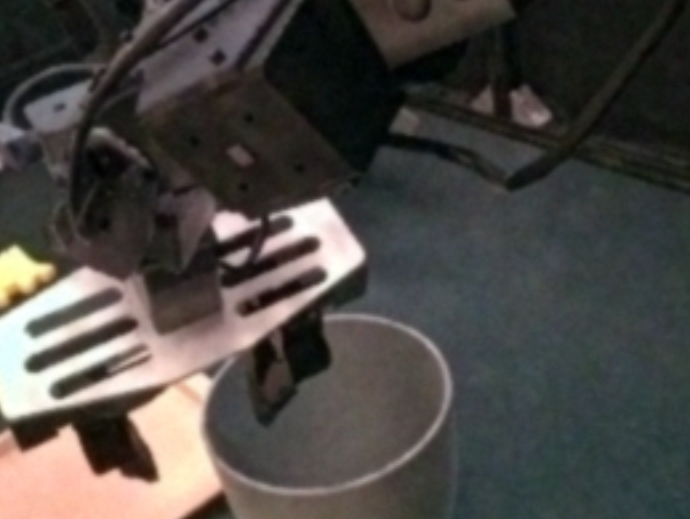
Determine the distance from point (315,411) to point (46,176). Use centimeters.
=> 51.5
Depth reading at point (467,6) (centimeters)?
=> 19.8
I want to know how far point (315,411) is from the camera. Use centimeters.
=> 58.8
